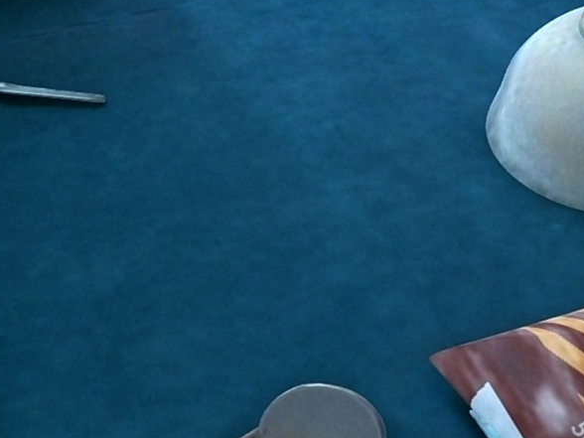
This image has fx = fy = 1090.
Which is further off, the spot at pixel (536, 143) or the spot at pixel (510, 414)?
The spot at pixel (536, 143).
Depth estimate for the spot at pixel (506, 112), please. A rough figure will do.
50 cm.
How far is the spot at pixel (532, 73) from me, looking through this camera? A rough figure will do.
49 cm.
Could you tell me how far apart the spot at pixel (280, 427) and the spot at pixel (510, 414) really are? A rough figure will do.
8 cm.
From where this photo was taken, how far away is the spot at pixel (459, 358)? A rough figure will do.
39 cm.
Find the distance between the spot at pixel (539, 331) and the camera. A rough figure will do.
39 cm.
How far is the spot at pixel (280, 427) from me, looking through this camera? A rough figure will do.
39 cm.
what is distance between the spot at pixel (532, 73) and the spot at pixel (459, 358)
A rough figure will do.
16 cm.
